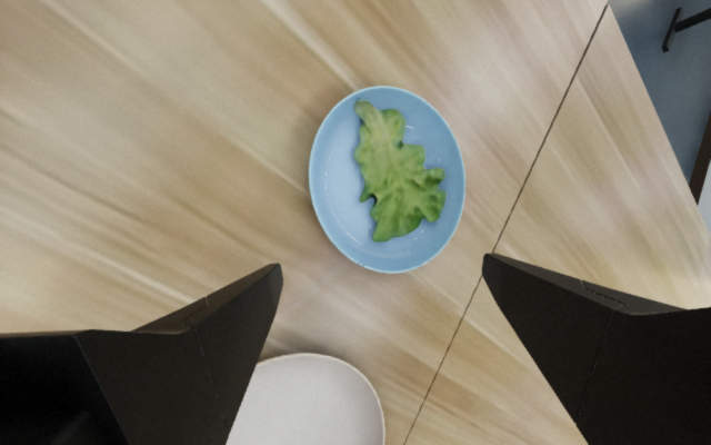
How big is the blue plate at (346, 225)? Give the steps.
Actual size ≈ 19.6 cm
Opposite edges: (387, 85), (387, 273)
Size in pixels = 273 - 85 = 188 px
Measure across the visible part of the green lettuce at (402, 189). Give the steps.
Actual size ≈ 14.3 cm
Opposite edges: (392, 109), (408, 233)
Size in pixels = √((408 - 392)² + (233 - 109)²) = 125 px
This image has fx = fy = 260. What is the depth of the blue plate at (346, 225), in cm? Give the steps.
Depth = focal length × actual size / size in pixels = 260 × 19.6 / 188 = 27.1 cm
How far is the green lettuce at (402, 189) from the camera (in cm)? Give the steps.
Depth = focal length × actual size / size in pixels = 260 × 14.3 / 125 = 29.7 cm
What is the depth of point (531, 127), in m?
0.42
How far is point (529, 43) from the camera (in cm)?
41.7
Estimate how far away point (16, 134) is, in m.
0.18
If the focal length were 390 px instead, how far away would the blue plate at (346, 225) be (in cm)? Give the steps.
Depth = focal length × actual size / size in pixels = 390 × 19.6 / 188 = 40.7 cm
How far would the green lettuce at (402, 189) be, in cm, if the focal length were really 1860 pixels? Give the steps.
Depth = focal length × actual size / size in pixels = 1860 × 14.3 / 125 = 212.8 cm
